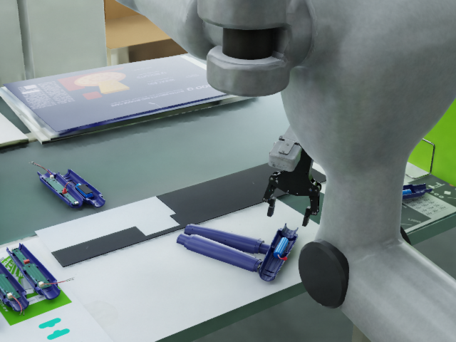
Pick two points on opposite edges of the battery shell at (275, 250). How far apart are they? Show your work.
Real span ≈ 3.4 cm
Endpoints: (269, 247), (287, 256)
Span in the image = √((287 − 269)² + (256 − 247)²) = 20 px
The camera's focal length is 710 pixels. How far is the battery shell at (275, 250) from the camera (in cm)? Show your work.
Depth = focal length × real span / span in the image = 710 × 3.4 / 20 = 120.7 cm
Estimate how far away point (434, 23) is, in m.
0.844
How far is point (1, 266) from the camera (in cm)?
119.0
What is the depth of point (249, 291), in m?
1.162
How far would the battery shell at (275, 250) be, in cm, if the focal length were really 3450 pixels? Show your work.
Depth = focal length × real span / span in the image = 3450 × 3.4 / 20 = 586.5 cm
